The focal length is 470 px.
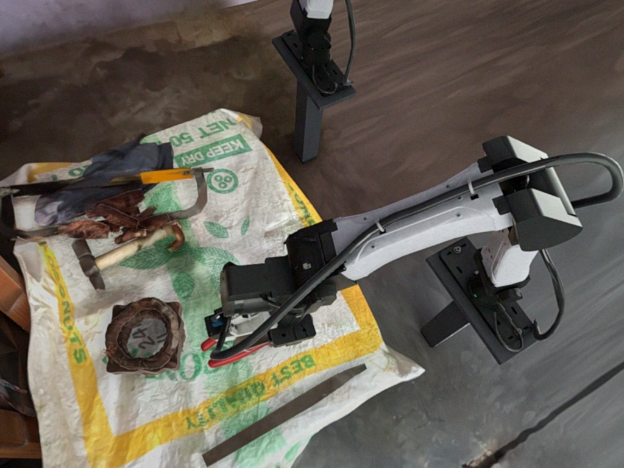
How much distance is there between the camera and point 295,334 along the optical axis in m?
0.659

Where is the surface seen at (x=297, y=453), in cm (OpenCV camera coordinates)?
(-2.2, 33.8, 72.5)

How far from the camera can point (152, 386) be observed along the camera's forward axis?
76.7 cm

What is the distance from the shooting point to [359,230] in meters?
0.500

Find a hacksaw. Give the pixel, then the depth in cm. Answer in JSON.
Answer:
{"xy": [6, 219], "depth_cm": 87.1}

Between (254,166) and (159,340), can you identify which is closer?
(159,340)

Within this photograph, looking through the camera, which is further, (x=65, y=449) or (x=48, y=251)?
(x=48, y=251)

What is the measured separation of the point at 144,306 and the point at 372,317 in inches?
15.32

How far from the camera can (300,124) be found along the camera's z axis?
1.233 m

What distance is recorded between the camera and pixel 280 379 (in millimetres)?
778

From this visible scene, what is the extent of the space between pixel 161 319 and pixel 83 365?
0.144 m

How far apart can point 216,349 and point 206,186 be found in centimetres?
43.1

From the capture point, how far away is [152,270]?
859mm

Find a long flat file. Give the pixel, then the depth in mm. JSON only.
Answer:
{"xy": [251, 432], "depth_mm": 732}

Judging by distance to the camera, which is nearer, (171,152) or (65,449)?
(65,449)

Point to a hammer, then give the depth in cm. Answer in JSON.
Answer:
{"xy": [89, 260], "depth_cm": 82.9}

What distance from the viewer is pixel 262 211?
0.918m

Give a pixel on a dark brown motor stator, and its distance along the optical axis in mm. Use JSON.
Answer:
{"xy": [174, 325], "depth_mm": 744}

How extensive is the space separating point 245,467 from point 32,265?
488 mm

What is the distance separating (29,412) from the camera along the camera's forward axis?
722mm

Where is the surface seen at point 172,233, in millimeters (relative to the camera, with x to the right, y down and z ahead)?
(-260, -1, 878)
